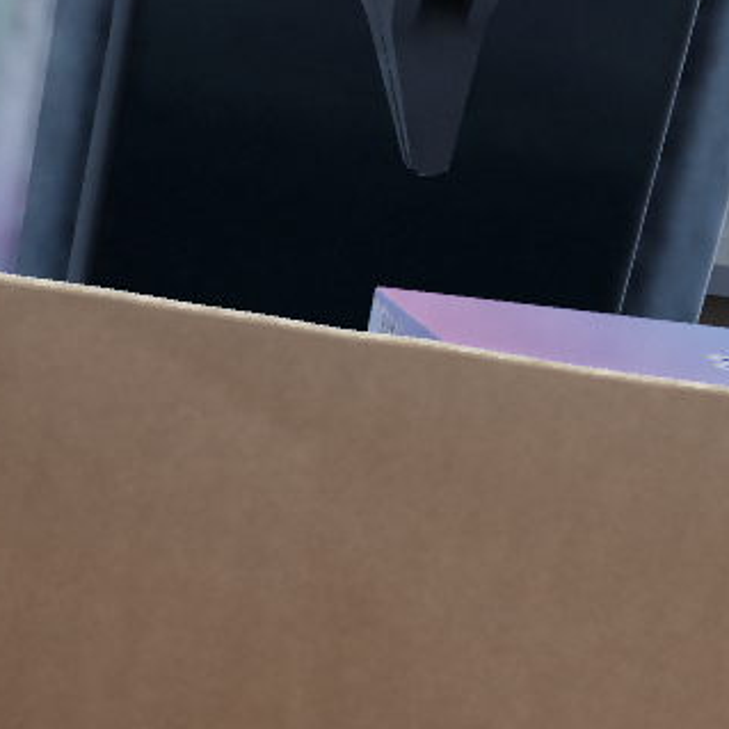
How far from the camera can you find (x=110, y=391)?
15.66 inches

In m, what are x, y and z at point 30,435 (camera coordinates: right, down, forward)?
(-0.044, 0.009, 0.397)

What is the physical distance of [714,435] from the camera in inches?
16.39

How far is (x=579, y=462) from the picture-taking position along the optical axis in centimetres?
41.3

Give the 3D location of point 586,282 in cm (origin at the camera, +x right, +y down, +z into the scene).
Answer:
(6.3, -2.3, 86.0)

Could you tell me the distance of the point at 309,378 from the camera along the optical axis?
40.3 centimetres

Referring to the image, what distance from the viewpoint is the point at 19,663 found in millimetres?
405

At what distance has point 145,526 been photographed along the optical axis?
404 mm

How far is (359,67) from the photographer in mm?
827

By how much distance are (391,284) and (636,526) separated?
1.446 ft

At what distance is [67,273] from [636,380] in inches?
18.38

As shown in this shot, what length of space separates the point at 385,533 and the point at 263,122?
431mm

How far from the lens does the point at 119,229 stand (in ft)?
2.754

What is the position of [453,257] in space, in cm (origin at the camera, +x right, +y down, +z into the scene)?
(2.5, -3.0, 85.3)

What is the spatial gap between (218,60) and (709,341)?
0.696 feet

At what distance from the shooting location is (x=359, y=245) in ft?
2.784

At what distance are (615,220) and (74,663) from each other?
0.466 m
